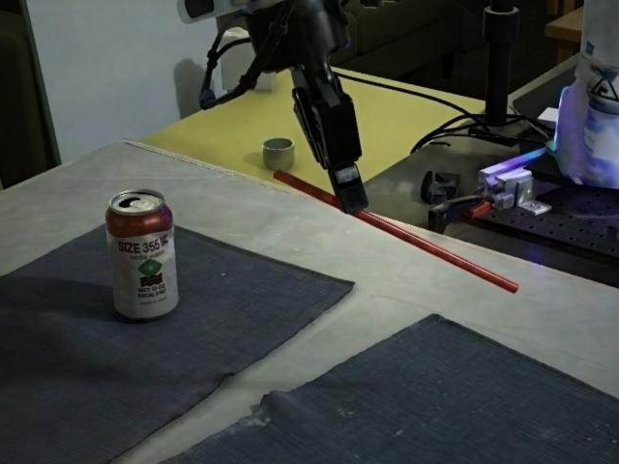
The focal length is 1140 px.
### Tell me the distance between pixel (x=75, y=273) and pixel (x=6, y=334). Answer in m. Answer in JSON.
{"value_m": 0.13}

### Estimate how far from the lens pixel (x=6, y=334) is. Answer in m. Answer in JSON.
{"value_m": 1.13}

### Pick the farther one: pixel (x=30, y=102) or pixel (x=75, y=273). Answer in JSON.
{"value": "pixel (x=30, y=102)"}

### Compare pixel (x=462, y=158) with the cup located at (x=273, y=152): which one is closer to the camera? Answer in JSON.
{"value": "pixel (x=462, y=158)"}

